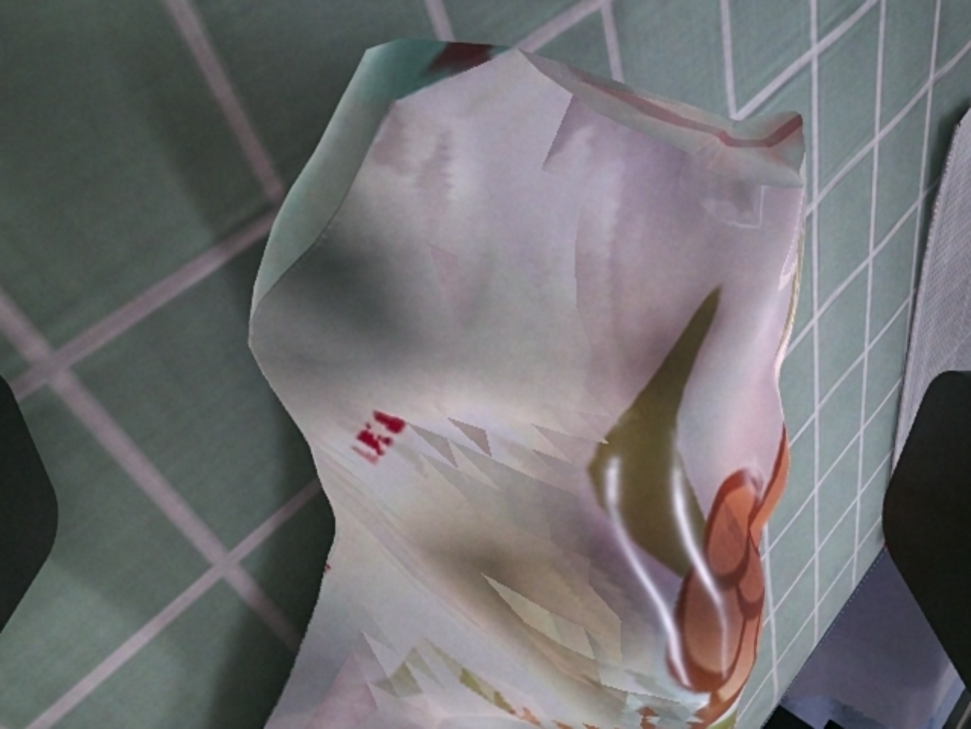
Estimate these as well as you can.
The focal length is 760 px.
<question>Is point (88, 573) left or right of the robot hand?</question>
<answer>Left.</answer>
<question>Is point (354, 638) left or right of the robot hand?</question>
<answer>Left.</answer>
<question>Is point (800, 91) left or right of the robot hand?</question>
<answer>Right.</answer>
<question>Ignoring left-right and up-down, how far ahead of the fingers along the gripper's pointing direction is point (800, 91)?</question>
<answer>152 millimetres.</answer>
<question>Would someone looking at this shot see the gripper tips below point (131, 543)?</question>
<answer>No.</answer>
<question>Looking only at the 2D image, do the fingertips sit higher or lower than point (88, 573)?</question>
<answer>Higher.</answer>
